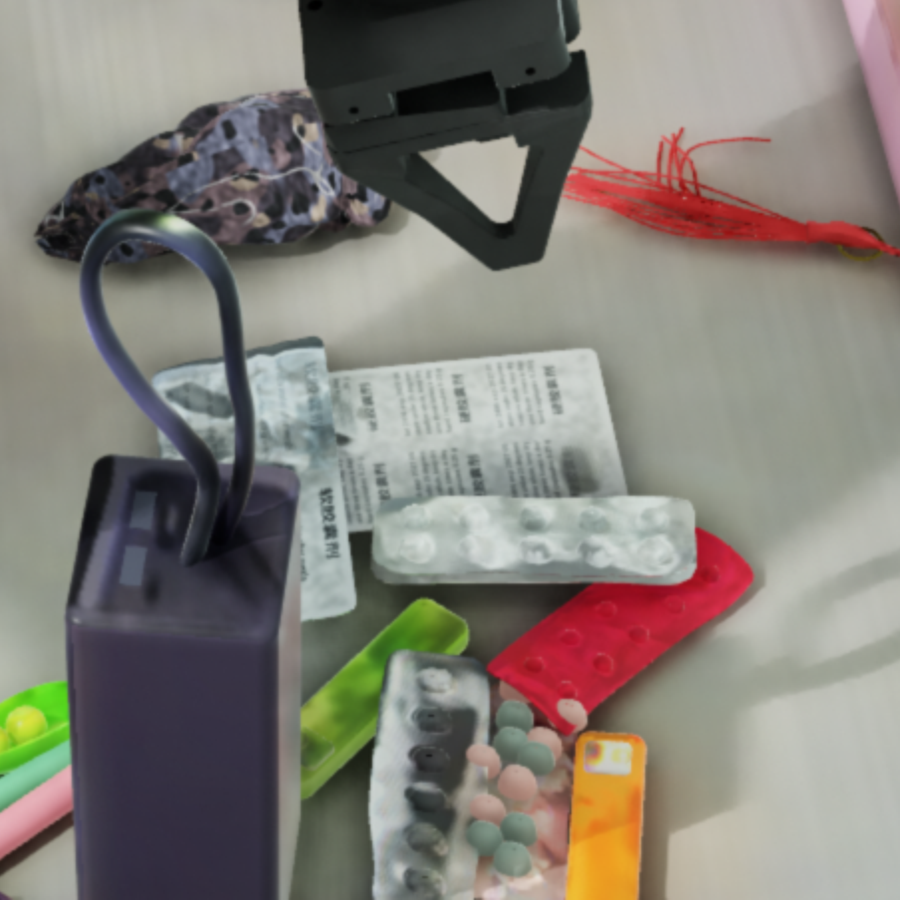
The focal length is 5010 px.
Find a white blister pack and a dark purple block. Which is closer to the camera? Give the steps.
White blister pack: at (530, 542), depth ≈ 134.4 cm
Dark purple block: at (188, 697), depth ≈ 119.0 cm
Compare the depths: 119.0 < 134.4
Closer to the camera: dark purple block
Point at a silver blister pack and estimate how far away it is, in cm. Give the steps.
Pixel: (413, 739)
Endpoints: (372, 773), (487, 777)
Size in pixels = sqrt((487 - 372)^2 + (777 - 773)^2) = 115 px
Actual size ≈ 3.0 cm
Distance from the camera = focal length * actual size / size in pixels = 5010 * 3.0 / 115 = 130.7 cm
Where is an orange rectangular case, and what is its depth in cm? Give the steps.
Pixel: (604, 773)
Endpoints: (571, 814), (642, 818)
Size in pixels = sqrt((642 - 571)^2 + (818 - 814)^2) = 71 px
Actual size ≈ 1.8 cm
Distance from the camera = focal length * actual size / size in pixels = 5010 * 1.8 / 71 = 127.0 cm
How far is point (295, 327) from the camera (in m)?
1.425
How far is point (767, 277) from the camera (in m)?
1.444
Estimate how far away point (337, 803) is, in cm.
130.3
